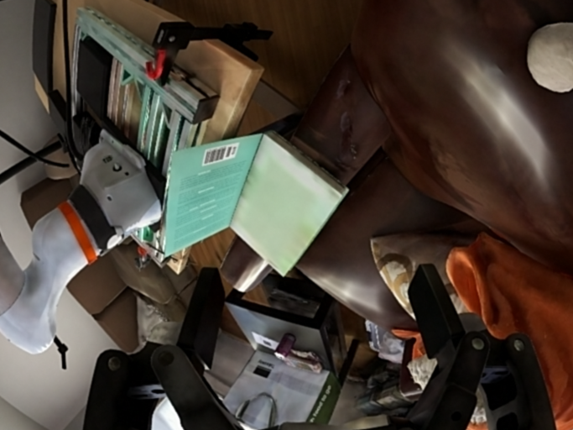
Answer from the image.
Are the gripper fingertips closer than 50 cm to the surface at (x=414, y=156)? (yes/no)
Yes
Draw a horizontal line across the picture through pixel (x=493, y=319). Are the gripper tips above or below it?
Above
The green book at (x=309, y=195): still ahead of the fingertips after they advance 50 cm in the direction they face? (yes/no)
No
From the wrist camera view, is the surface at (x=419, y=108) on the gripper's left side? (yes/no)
No
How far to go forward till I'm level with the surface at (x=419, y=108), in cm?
14.6 cm
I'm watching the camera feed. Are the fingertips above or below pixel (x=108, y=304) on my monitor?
Above
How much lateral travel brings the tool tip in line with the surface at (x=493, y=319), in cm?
Right: 21.2 cm
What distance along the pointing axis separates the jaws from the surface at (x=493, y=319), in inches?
0.7 in
